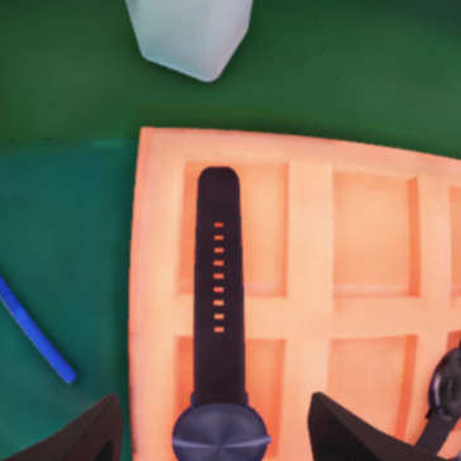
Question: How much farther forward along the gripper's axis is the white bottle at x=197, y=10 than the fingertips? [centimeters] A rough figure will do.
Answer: 7 cm along the approach axis.

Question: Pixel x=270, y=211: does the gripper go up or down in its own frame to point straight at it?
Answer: It's up in the gripper's frame.

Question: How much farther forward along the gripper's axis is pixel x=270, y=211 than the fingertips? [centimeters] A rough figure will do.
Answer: 9 cm along the approach axis.

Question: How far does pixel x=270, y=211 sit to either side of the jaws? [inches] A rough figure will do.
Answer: Approximately 1 in right.

